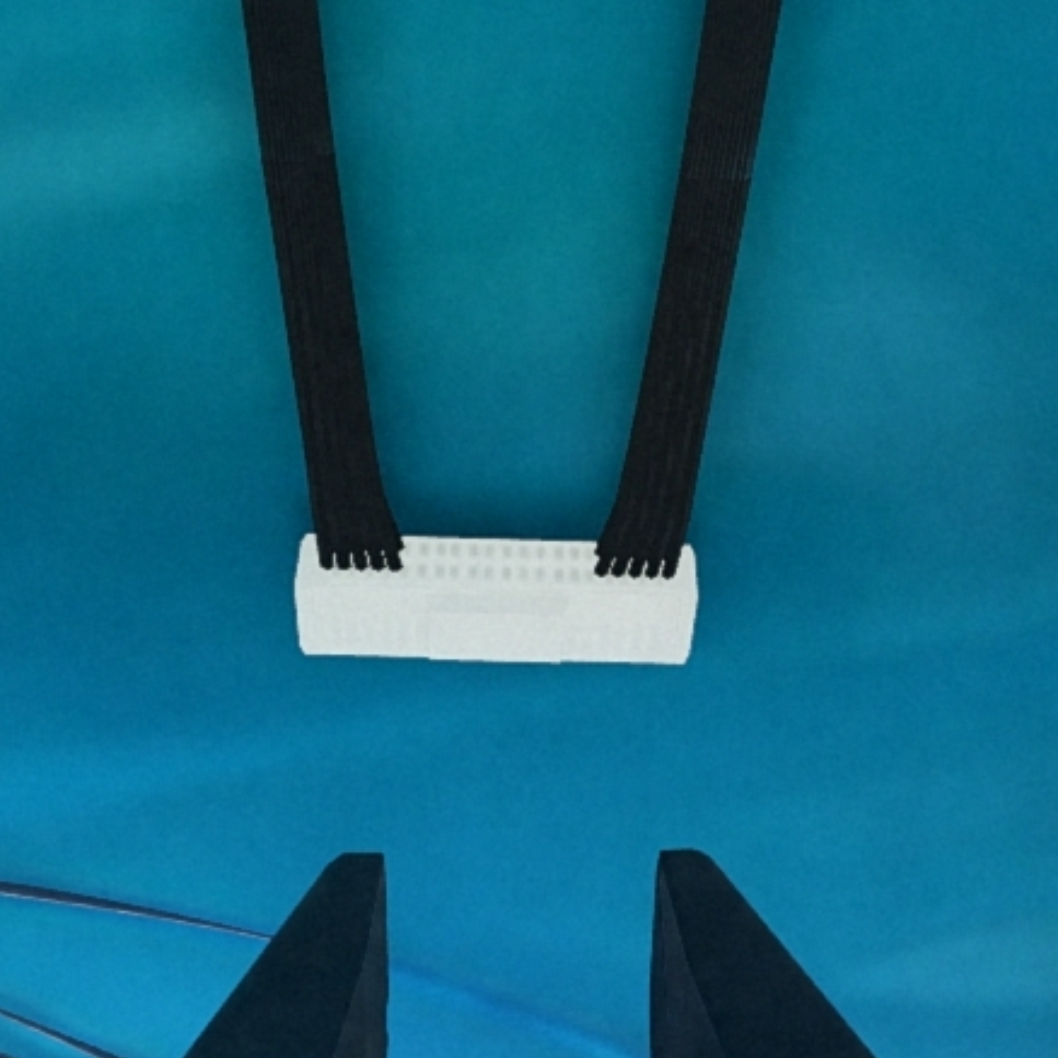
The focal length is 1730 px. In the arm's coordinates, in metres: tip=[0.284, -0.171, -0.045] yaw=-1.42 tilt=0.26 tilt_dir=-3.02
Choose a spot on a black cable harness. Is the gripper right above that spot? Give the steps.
Black cable harness: at (324, 264)
Going straight down, the gripper lands at: (522, 654)
Error right in the image ~ -0.013 m
Error up in the image ~ 0.033 m
Image right, in the arm's axes = (cos(yaw), sin(yaw)) = (cos(-1.42), sin(-1.42)) = (0.150, -0.989)
Image up, in the arm's axes = (-sin(yaw), cos(yaw)) = (0.989, 0.150)
Move = error right * image right + error up * image up = -0.013 * (0.150, -0.989) + 0.033 * (0.989, 0.150) = (0.031, 0.018) m
Goal = tip + move = (0.284, -0.171) + (0.031, 0.018) = (0.315, -0.153) m
Distance to move = sqrt(0.031**2 + 0.018**2) = 0.036 m
Lined up (within 0.02 m)? 0.036 >= 0.02, so no
